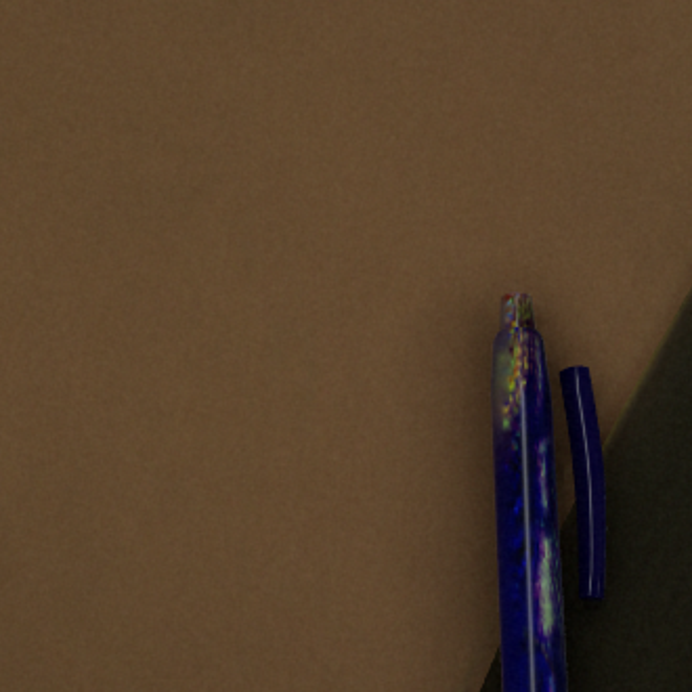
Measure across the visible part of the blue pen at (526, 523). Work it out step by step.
Actual span ≈ 1.1 cm
Edge pixels: (495, 525), (557, 522)
Span in pixels = √((557 − 495)² + (525 − 522)²) = 62 px
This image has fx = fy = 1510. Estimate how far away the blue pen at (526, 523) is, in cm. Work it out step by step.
Distance = focal length × actual span ÷ span in pixels = 1510 × 1.1 ÷ 62 = 26.8 cm
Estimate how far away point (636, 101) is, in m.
0.299
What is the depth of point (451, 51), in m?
0.305
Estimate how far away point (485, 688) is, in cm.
25.9
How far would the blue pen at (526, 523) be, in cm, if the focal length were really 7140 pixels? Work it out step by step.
Distance = focal length × actual span ÷ span in pixels = 7140 × 1.1 ÷ 62 = 126.7 cm
